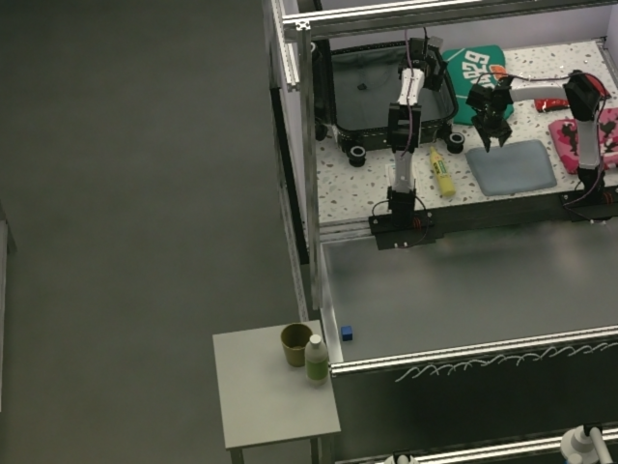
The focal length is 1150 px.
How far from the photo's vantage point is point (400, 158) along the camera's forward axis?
332.2cm

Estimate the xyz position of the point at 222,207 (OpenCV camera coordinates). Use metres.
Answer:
(-0.355, -0.101, 4.706)

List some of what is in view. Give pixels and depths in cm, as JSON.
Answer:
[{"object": "green label bottle", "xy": [313, 360], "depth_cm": 309.1}, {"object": "blue grey folded cloth", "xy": [513, 159], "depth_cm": 372.6}, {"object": "yellow bottle", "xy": [443, 178], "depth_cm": 365.0}]

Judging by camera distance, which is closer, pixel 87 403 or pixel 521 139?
pixel 521 139

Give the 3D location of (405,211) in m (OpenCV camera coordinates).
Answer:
(0.293, -0.063, 3.497)

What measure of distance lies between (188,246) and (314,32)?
6.772 feet

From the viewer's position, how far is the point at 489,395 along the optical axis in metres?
4.063

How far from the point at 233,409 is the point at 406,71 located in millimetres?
1100

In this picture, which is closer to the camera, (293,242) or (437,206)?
(437,206)

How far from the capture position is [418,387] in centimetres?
409.7

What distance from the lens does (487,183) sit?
3.661 metres

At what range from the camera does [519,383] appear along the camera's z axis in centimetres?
409.3

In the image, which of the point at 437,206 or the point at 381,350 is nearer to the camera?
the point at 381,350

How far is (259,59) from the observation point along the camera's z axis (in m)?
5.310

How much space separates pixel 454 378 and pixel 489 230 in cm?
78.8

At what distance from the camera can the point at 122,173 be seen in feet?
15.928

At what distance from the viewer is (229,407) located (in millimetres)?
3155

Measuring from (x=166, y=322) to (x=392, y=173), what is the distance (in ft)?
3.782
